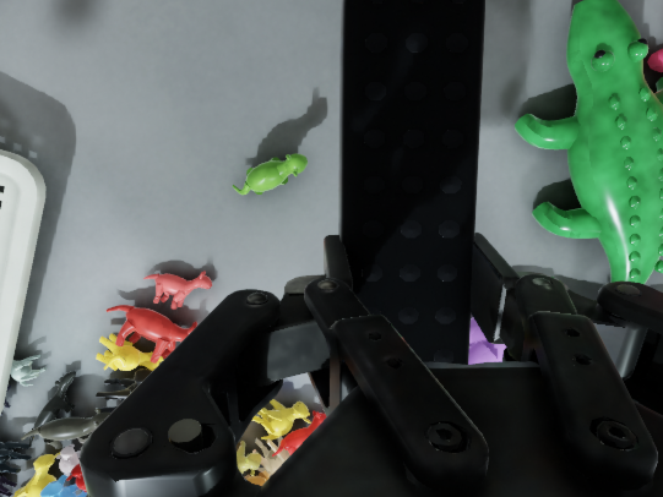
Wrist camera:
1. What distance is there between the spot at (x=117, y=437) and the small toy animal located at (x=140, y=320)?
23.2 centimeters
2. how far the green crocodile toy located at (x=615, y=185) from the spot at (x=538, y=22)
10.6 centimeters
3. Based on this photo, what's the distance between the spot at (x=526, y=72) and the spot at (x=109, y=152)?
25.6 centimeters
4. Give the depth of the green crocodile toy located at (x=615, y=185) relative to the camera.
27.2 centimeters
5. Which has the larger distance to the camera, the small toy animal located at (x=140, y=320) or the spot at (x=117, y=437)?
The small toy animal located at (x=140, y=320)
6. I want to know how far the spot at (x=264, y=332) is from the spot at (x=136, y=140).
22.0 centimeters
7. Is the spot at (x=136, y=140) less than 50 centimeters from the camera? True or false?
True
